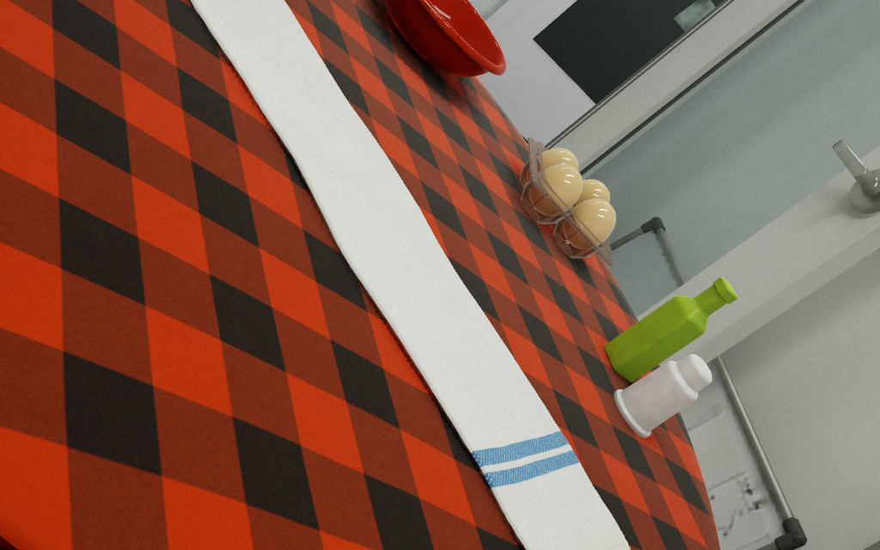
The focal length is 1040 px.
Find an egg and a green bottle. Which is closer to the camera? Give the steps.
Egg: at (561, 176), depth: about 95.8 cm
Green bottle: at (691, 318), depth: about 85.6 cm
Depths: 85.6 < 95.8
Closer to the camera: green bottle
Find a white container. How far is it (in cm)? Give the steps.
Pixel: (644, 411)
Edge pixels: (624, 419), (702, 359)
Size in pixels = sqrt((702 - 624)^2 + (419 - 359)^2) = 98 px
Physical size: about 7.7 cm
Depth = focal length * physical size / size in pixels = 1040 * 7.7 / 98 = 81.7 cm
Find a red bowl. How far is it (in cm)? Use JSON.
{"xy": [473, 52], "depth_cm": 95.6}
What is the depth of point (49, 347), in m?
0.373
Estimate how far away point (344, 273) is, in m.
0.595
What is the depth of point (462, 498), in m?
0.542
